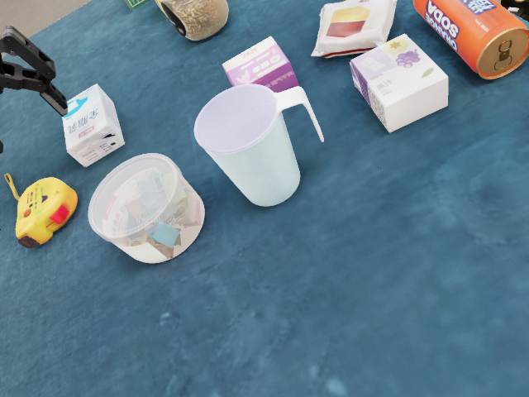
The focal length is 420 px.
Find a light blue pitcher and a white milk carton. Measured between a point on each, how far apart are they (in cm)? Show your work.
Light blue pitcher: at (261, 163), depth ≈ 37.4 cm
White milk carton: at (89, 123), depth ≈ 56.6 cm
Gap across the image ≈ 24.2 cm
Depth gap = 56.6 − 37.4 = 19.2 cm
Total distance = √(gap across the image² + depth gap²) = √(24.2² + 19.2²) = 30.9 cm
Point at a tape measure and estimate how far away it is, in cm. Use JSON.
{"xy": [42, 197], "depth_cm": 51.7}
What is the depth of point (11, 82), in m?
0.443
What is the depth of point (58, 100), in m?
0.485
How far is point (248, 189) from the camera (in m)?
0.411
